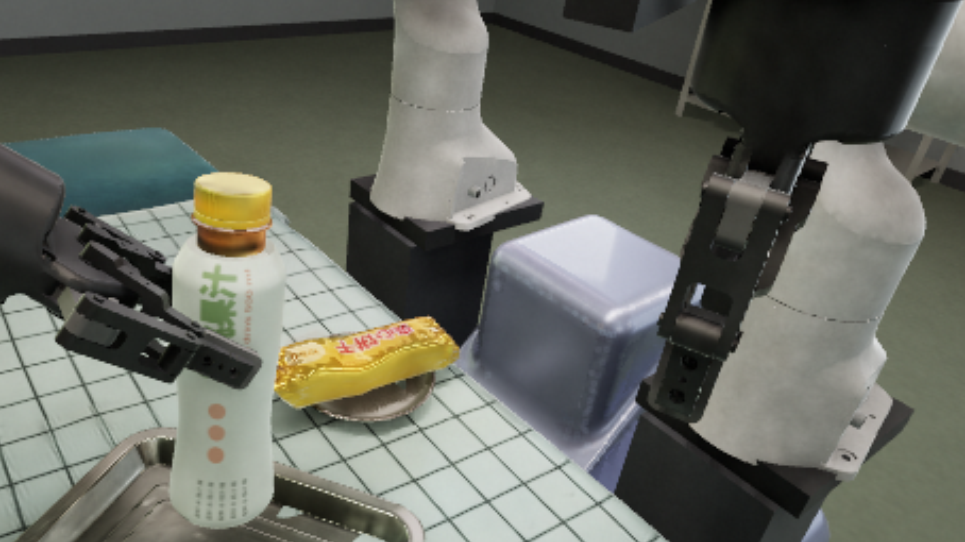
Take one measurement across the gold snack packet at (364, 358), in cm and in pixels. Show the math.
True size ≈ 5.0 cm
Edge pixels: (358, 331), (371, 388)
Size in pixels = √((371 - 358)² + (388 - 331)²) = 58 px
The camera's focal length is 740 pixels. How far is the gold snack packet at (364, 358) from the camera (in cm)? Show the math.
Depth = focal length · true size / size in pixels = 740 · 5.0 / 58 = 63.8 cm
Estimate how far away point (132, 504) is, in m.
0.534
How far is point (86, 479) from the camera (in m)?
0.524
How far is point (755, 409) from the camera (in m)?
0.610
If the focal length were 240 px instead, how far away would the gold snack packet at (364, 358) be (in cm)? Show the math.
Depth = focal length · true size / size in pixels = 240 · 5.0 / 58 = 20.7 cm
